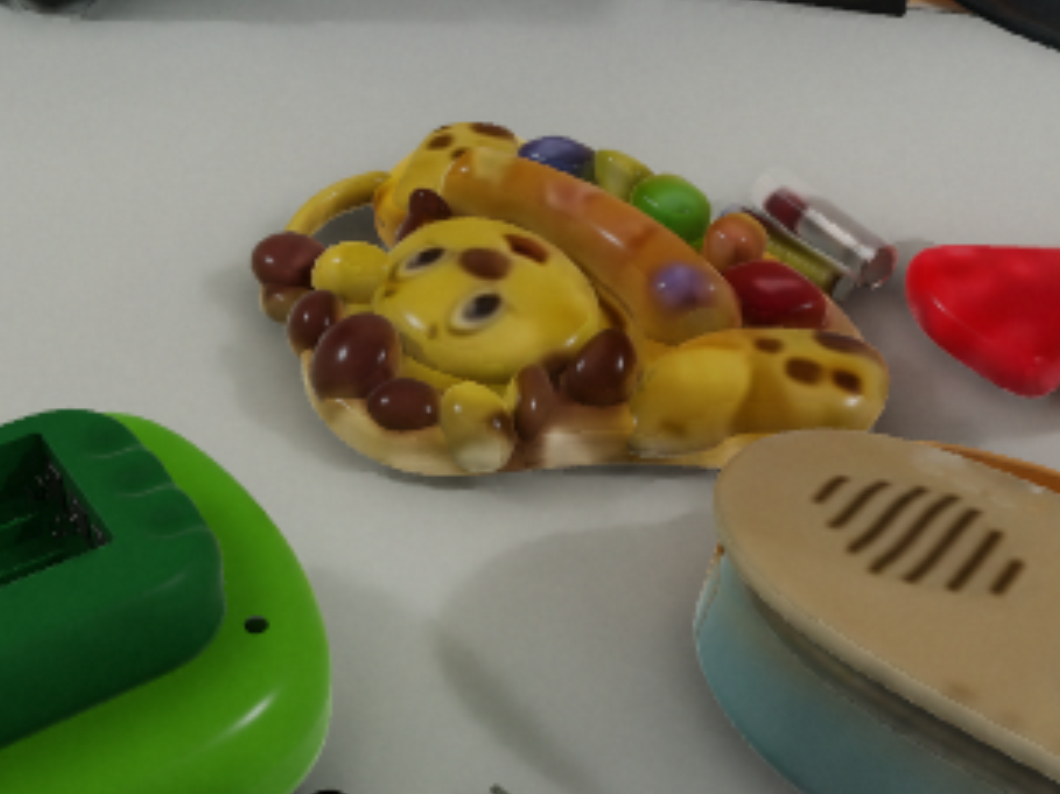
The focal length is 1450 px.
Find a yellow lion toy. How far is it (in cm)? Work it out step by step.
Position in the image: (662, 302)
Endpoints: (259, 305), (817, 288)
Span in pixels = √((817 - 259)² + (305 - 288)²) = 558 px
Physical span ≈ 14.2 cm
Distance = focal length × physical span / span in pixels = 1450 × 14.2 / 558 = 36.9 cm
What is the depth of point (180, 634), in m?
0.234
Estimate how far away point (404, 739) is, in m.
0.277
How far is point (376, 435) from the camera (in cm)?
33.3
